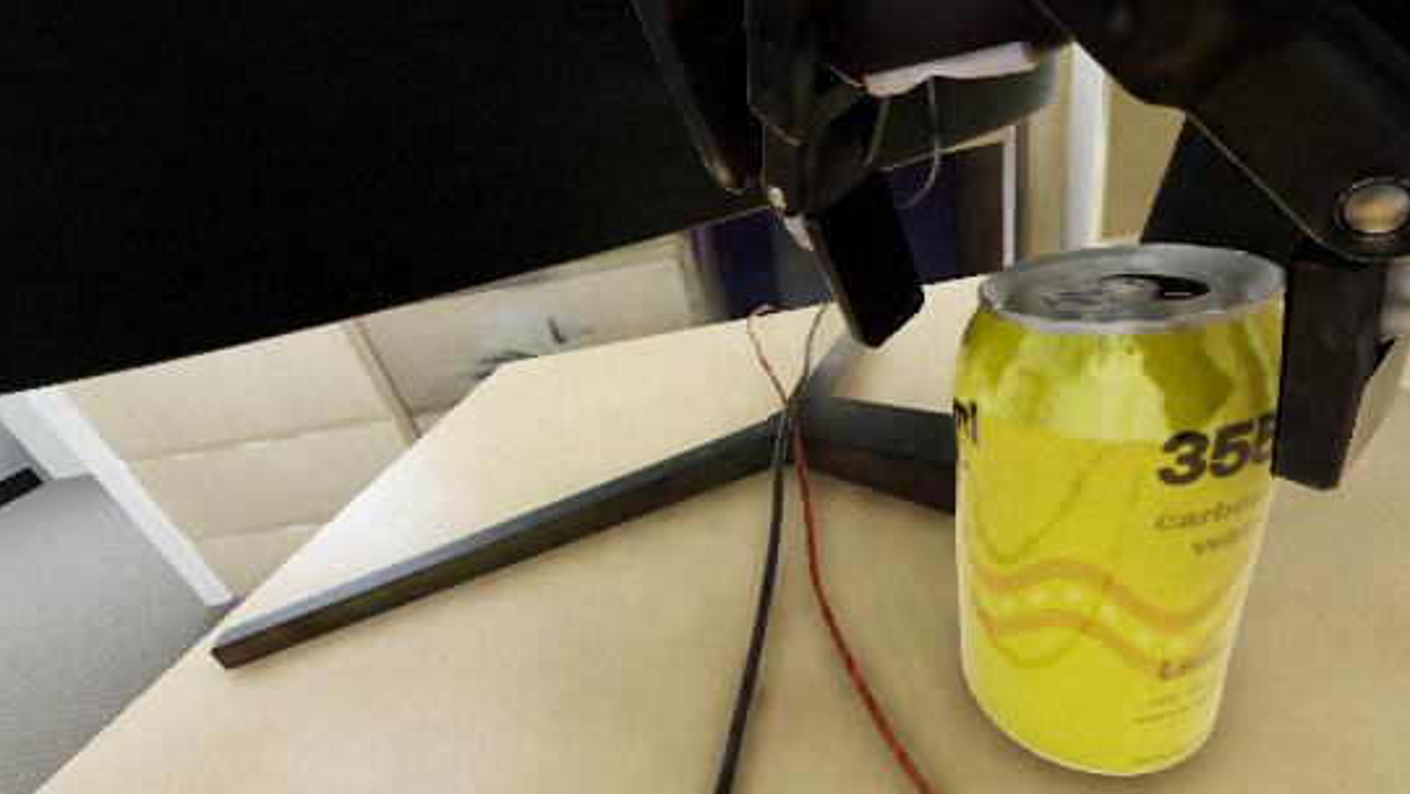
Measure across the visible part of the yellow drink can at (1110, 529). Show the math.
Actual size: about 12.6 cm
Endpoints: (1101, 772), (1121, 245)
Size in pixels = sqrt((1121 - 1101)^2 + (772 - 245)^2) = 527 px
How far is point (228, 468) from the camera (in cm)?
146.5
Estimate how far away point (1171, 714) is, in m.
0.14
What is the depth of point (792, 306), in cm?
151.8
